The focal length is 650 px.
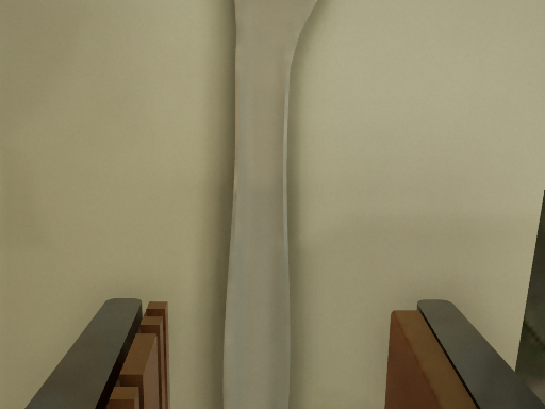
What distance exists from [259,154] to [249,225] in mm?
11

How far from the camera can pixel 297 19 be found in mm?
100

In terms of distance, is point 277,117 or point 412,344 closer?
point 412,344

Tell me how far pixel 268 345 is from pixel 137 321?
0.040 meters

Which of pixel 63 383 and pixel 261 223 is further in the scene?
pixel 261 223

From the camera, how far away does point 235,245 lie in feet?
0.340

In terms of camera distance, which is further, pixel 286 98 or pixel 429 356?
pixel 286 98

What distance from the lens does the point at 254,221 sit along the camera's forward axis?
0.104 metres

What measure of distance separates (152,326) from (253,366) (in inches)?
1.75

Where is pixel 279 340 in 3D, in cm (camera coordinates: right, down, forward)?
(0.1, 2.2, 10.6)

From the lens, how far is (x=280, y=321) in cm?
10.6

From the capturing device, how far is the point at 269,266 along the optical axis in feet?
0.344

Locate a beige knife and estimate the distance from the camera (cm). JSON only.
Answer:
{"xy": [266, 343], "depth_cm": 10.6}

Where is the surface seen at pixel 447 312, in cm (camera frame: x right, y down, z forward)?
(1.9, 1.2, 7.1)

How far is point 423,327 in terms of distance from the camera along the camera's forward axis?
0.223 feet

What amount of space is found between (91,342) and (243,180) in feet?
0.149

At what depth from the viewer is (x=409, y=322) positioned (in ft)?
0.227

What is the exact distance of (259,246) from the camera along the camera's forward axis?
104 mm
